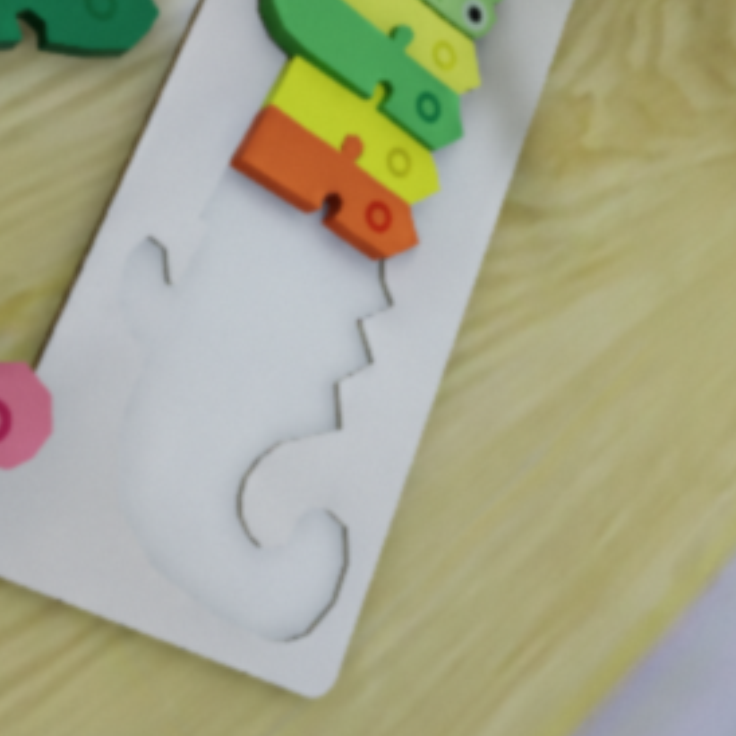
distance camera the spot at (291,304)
Maybe 30.4 centimetres.
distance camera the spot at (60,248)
Maybe 26.0 centimetres.
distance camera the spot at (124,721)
Maybe 26.6 centimetres.
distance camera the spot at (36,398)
Maybe 20.6 centimetres.
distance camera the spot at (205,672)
Maybe 28.3 centimetres.
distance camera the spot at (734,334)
Maybe 45.2 centimetres.
